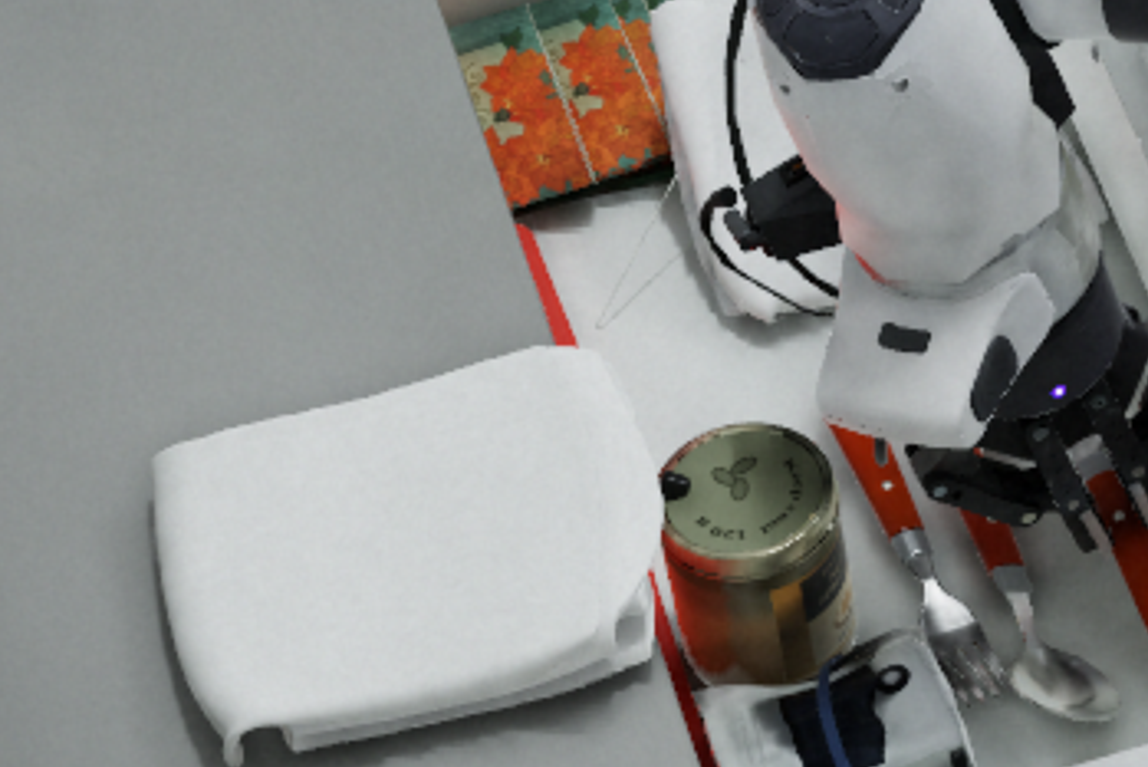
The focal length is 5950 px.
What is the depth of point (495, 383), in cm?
220.7
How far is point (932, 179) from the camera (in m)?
2.131
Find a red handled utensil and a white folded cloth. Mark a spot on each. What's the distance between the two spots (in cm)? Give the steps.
Red handled utensil: at (1047, 683), depth ≈ 235.8 cm
White folded cloth: at (343, 600), depth ≈ 215.3 cm
Gap in the image plane ≈ 26.1 cm
Depth gap = 235.8 - 215.3 = 20.5 cm
Total distance = √(gap in the image plane² + depth gap²) = √(26.1² + 20.5²) = 33.2 cm
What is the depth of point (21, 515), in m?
2.231
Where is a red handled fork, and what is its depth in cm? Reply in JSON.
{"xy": [948, 617], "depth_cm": 238.7}
